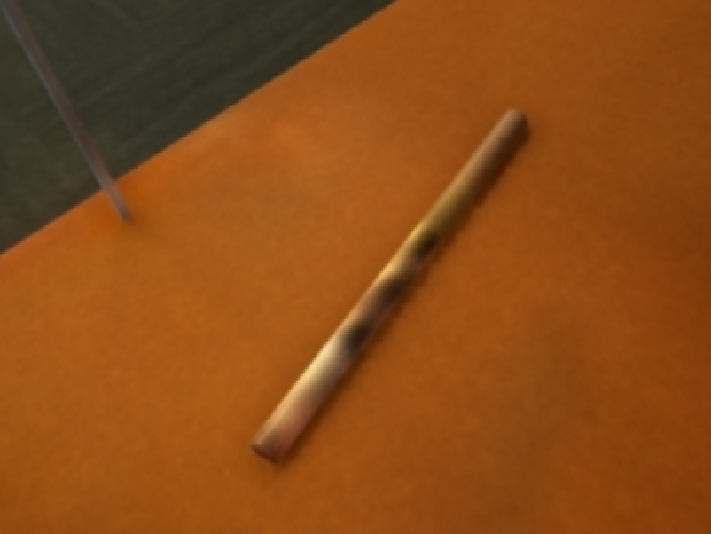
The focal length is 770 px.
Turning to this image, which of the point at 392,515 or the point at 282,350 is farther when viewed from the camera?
the point at 282,350

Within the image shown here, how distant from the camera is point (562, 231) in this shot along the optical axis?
213 mm

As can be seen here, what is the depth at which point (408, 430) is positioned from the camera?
0.603ft

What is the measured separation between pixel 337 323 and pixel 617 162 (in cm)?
9.4

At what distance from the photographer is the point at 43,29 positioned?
144.8 centimetres

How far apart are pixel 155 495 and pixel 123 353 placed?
0.044 metres

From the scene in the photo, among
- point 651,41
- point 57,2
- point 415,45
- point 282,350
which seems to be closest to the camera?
point 282,350

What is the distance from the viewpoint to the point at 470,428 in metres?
0.182

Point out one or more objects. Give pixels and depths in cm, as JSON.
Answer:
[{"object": "thin brown stick", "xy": [490, 151], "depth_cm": 23.0}]

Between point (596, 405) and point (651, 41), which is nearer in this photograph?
point (596, 405)

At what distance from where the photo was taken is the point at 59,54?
1379 millimetres

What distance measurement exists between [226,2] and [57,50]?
32.8 cm

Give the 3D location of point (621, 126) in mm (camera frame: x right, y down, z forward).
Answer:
(79, -42, 235)

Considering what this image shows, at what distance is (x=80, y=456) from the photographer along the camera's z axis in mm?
193

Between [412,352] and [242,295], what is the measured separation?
0.052 meters

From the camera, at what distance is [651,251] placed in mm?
205

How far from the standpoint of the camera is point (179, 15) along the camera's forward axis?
1.392m

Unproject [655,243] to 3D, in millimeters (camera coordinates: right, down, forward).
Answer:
(77, -6, 206)
